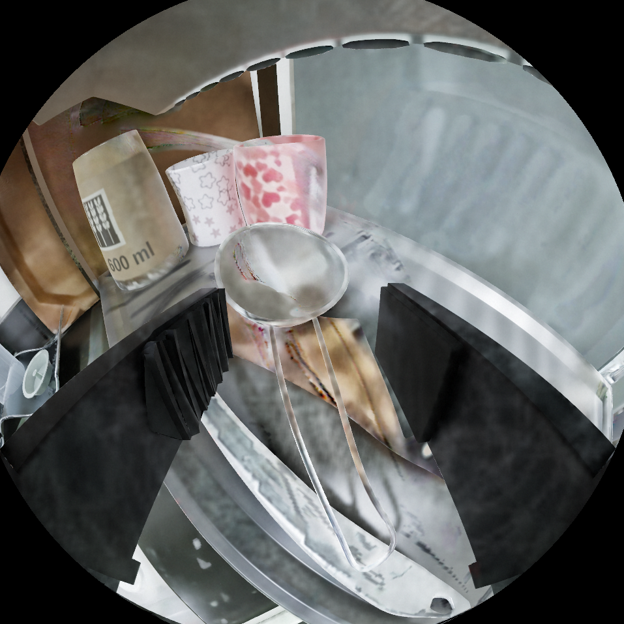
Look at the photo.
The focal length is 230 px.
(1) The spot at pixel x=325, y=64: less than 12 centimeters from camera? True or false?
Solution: False.
